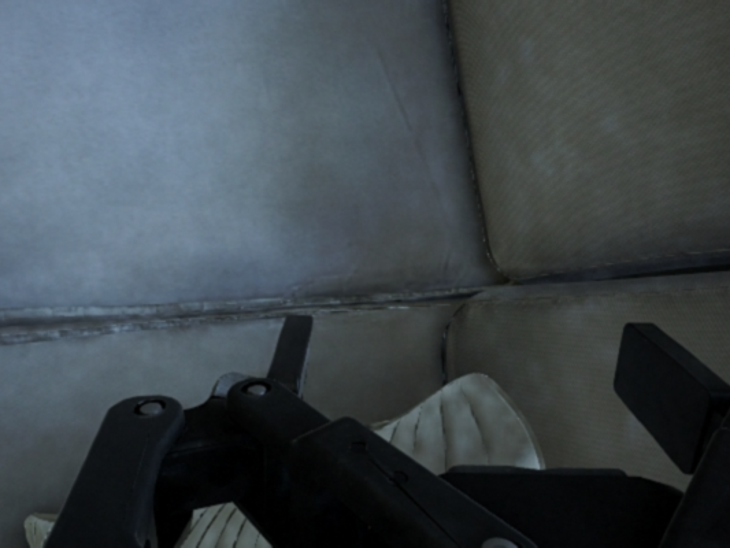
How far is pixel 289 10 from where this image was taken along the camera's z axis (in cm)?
40.3

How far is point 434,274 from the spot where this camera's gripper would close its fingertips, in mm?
297

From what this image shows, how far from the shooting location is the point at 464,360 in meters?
0.41

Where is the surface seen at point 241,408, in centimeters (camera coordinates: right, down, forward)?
(-2.3, 2.5, 10.4)

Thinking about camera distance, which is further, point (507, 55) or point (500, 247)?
point (500, 247)

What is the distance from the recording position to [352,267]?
425 millimetres

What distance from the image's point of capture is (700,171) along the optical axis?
307 mm

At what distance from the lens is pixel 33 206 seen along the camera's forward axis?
321 mm

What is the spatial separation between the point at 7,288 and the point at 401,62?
31.7 centimetres

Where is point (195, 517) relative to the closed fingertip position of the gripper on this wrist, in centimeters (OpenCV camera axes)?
(-9.9, 8.6, 6.9)

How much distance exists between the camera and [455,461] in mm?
178

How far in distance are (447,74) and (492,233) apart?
0.460 ft

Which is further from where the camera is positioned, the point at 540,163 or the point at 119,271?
the point at 540,163

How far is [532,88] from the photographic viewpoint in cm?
36.7

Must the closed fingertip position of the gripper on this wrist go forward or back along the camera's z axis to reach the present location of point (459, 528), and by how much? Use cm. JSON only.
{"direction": "back", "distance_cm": 9.7}

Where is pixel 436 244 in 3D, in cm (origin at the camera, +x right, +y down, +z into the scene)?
(5.7, -2.4, 46.2)

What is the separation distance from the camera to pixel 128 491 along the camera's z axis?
83 mm

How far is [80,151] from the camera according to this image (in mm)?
331

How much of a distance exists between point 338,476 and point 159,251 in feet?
1.00

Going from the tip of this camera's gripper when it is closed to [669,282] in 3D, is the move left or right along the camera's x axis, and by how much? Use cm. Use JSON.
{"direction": "right", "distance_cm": 14.1}

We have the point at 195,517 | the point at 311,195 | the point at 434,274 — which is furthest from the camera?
the point at 434,274

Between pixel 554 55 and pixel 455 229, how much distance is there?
16.0 cm

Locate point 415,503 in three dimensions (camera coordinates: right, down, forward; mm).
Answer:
(7, 31, 77)

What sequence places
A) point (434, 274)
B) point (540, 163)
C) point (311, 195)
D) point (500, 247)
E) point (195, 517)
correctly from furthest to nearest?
point (434, 274) > point (500, 247) > point (311, 195) > point (540, 163) > point (195, 517)

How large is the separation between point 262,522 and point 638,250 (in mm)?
312

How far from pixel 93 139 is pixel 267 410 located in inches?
11.47

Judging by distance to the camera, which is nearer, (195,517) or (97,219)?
(195,517)
